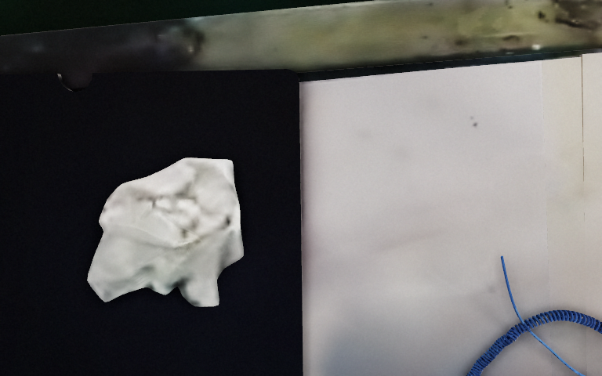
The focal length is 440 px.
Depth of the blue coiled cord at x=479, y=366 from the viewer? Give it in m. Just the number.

0.385

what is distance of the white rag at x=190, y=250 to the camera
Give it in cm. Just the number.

37.9

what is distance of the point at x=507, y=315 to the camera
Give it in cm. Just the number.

38.5

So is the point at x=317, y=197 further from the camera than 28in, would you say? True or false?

false

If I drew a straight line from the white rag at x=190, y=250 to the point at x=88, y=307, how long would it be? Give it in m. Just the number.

0.111

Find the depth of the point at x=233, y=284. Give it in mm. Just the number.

388

